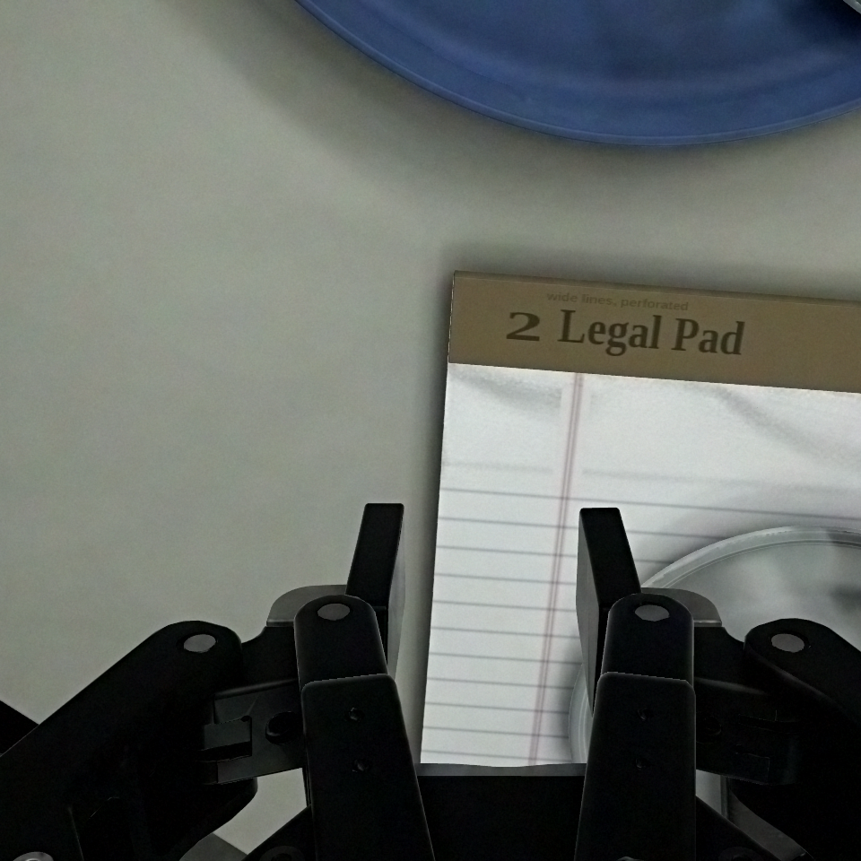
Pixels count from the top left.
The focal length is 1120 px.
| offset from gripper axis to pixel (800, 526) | right by 85 mm / down by 38 mm |
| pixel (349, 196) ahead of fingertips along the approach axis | 96 mm |
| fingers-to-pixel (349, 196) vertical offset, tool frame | up by 48 mm |
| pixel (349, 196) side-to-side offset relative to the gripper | left by 33 mm |
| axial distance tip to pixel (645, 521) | 89 mm |
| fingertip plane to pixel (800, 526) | 82 mm |
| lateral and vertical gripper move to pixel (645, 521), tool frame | right by 45 mm / down by 40 mm |
